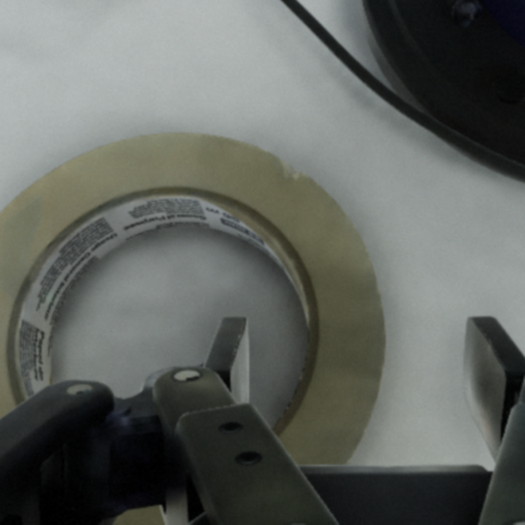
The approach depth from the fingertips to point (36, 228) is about 0.8 in.
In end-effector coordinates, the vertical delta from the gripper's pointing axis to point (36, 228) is 1.1 in up.
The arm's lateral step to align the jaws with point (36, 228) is 3.4 in left.
